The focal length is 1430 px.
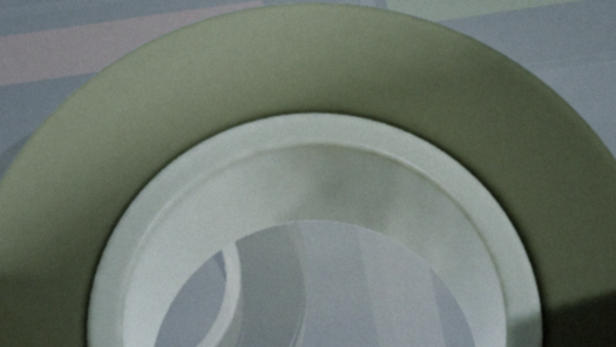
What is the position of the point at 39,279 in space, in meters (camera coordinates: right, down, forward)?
(-0.020, 0.008, 0.109)

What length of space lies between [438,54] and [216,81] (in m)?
0.018

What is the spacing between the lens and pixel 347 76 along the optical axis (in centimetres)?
11.5

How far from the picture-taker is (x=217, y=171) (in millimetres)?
112

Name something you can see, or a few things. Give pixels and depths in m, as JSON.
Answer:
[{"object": "olive tape roll", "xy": [462, 138], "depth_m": 0.113}]

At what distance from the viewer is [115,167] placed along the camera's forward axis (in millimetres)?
112

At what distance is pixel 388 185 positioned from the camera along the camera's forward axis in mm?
118

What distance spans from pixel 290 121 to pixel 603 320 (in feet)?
0.094

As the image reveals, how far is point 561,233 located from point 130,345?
0.114ft

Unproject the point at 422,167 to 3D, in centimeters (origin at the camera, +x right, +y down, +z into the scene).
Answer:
(0.9, -0.1, 11.2)

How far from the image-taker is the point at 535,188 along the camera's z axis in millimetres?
111

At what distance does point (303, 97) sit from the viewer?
11.4 centimetres

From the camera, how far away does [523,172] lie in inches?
4.40

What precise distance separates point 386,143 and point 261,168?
1.1 cm

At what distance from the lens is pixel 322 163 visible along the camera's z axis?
0.117m
